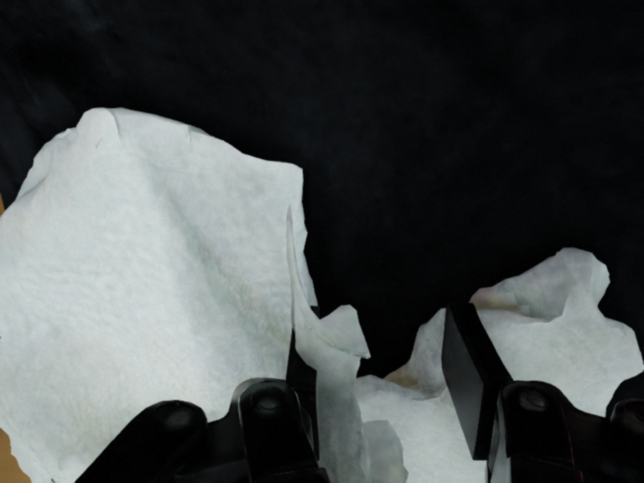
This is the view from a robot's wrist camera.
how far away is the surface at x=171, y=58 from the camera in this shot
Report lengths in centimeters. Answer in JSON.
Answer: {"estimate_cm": 18.0}
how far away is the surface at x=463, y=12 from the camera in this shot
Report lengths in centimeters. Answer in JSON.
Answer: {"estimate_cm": 15.9}
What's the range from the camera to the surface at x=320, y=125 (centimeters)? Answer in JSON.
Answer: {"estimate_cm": 18.1}
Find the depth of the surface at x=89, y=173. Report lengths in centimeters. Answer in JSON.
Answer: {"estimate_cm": 17.1}
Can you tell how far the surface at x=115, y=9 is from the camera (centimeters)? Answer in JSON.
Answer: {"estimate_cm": 17.5}
